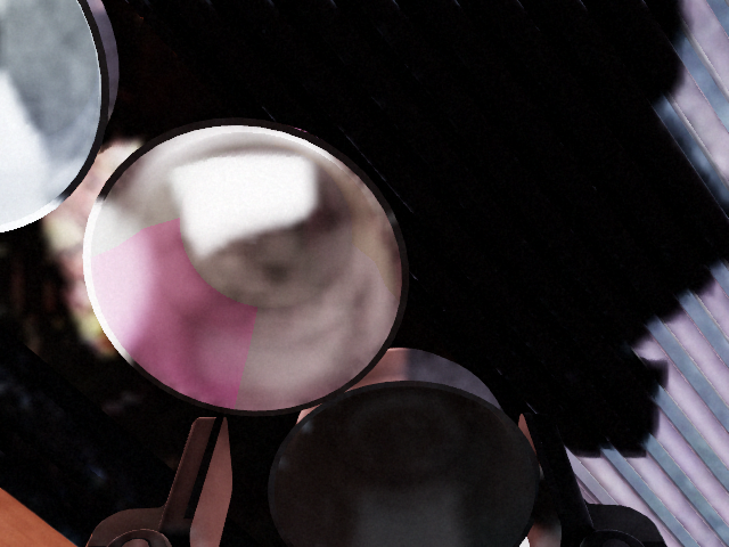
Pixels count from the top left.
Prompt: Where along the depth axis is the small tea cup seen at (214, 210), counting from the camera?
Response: Approx. 6.0 inches

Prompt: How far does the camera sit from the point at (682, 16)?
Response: Approx. 5.7 inches

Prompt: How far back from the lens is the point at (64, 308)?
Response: Approx. 6.6 inches

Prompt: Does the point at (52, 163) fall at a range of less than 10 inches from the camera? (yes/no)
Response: Yes

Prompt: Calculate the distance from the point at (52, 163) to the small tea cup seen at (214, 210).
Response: Approx. 1.3 inches

